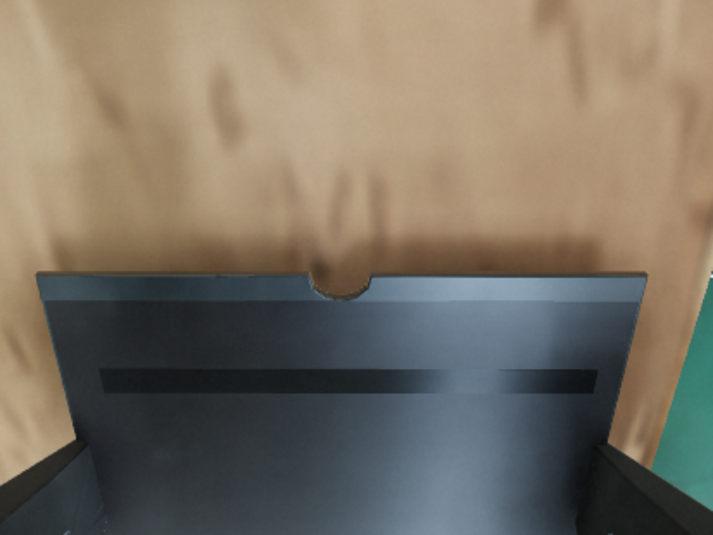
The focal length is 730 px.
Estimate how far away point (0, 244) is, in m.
0.109
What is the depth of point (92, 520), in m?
0.112
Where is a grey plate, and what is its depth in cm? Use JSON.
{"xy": [385, 504], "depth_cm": 11.7}
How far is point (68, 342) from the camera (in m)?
0.101
